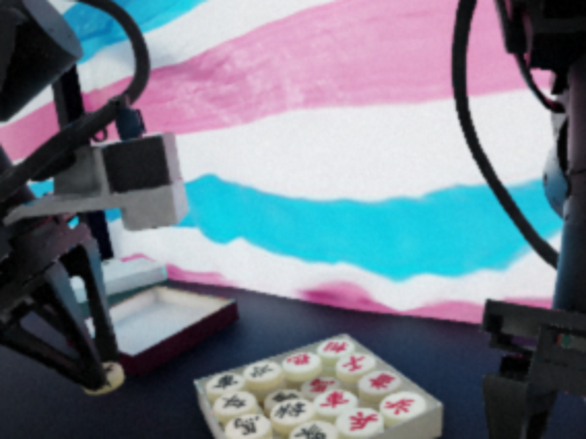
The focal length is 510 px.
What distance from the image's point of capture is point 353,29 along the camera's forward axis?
354 mm

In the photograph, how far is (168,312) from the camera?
0.508 meters

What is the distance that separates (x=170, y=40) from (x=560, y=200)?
0.428m

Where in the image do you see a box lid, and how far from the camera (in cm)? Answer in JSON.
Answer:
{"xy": [176, 316], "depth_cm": 49.4}

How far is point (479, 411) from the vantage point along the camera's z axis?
0.934 ft

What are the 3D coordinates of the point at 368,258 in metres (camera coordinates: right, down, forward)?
(0.064, 0.033, 0.429)

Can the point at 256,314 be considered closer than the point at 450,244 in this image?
No

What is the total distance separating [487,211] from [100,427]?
1.023ft

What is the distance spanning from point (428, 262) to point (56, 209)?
0.929ft

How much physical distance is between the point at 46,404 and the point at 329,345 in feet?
0.732

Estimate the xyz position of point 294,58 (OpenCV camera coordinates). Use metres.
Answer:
(0.003, -0.129, 0.398)

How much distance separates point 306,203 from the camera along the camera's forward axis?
43.7 cm

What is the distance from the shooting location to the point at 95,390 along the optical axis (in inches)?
10.44

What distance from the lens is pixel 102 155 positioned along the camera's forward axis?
22.9 cm

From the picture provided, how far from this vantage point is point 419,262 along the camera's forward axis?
1.325 ft

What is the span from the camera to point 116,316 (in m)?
0.499
